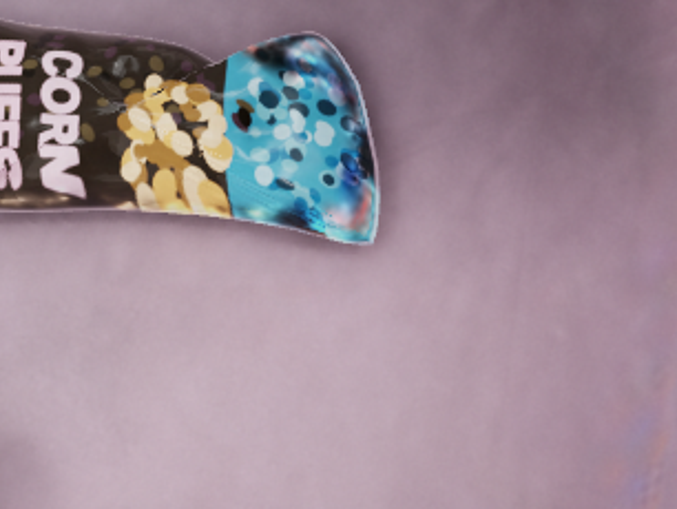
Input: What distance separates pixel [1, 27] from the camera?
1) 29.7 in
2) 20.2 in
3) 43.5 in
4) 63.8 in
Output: 2) 20.2 in
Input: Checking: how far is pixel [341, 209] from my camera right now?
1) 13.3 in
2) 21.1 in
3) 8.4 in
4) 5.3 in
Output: 2) 21.1 in
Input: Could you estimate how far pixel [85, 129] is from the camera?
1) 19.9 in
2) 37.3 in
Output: 1) 19.9 in
